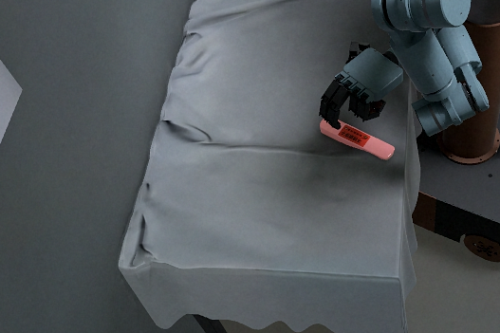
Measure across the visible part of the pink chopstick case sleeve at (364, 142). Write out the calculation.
Actual size ≈ 19.3 cm
Endpoints: (320, 121), (390, 155)
Size in the image = √((390 - 320)² + (155 - 121)²) = 78 px
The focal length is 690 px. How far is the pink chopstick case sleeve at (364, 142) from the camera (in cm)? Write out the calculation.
Depth = focal length × actual size / size in the image = 690 × 19.3 / 78 = 170.7 cm
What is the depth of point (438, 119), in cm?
140.7
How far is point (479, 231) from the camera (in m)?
2.09
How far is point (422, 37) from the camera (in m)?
1.27
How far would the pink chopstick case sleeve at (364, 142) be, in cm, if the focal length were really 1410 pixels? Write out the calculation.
Depth = focal length × actual size / size in the image = 1410 × 19.3 / 78 = 348.9 cm
